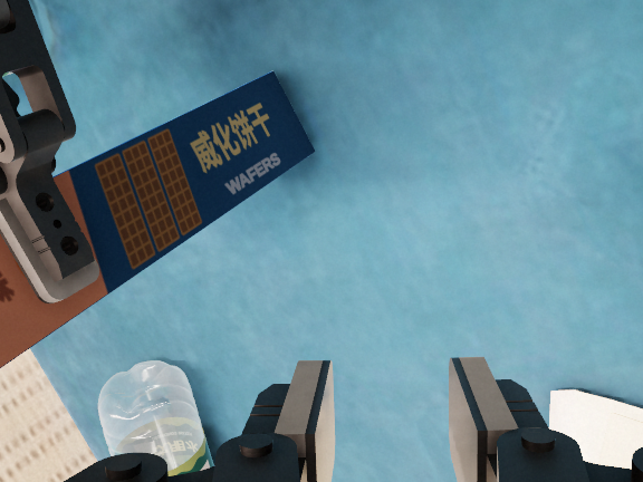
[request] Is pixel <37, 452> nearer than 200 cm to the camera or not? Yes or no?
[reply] Yes
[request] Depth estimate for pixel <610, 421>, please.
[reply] 35.1 cm
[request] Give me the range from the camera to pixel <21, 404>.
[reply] 90.8 cm
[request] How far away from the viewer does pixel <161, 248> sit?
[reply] 29.9 cm
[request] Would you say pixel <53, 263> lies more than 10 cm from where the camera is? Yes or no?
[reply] Yes
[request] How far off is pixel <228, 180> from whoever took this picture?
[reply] 33.5 cm
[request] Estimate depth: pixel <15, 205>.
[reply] 24.8 cm
